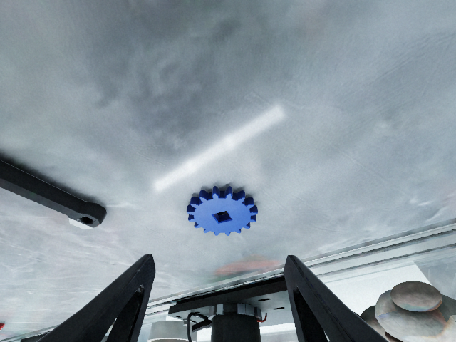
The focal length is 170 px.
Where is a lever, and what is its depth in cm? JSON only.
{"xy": [42, 192], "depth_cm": 10.8}
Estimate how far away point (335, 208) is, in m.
0.133
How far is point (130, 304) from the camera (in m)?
0.078
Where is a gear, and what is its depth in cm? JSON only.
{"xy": [209, 221], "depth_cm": 13.0}
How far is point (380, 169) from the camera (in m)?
0.109
